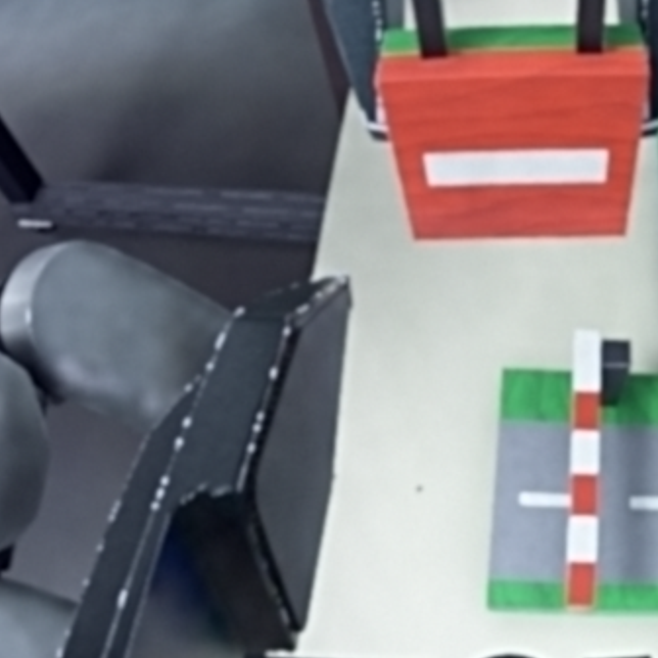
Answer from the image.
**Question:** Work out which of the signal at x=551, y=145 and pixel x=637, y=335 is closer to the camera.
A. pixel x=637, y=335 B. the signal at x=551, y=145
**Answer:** B

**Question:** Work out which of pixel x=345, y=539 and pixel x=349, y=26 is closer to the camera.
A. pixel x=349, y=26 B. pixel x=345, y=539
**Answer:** A

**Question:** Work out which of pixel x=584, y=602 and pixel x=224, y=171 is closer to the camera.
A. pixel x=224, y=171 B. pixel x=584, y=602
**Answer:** B

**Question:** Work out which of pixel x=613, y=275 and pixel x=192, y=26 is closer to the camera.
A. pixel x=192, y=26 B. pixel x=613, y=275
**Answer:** B

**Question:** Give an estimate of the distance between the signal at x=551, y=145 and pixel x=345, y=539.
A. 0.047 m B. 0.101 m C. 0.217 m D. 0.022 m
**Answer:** C

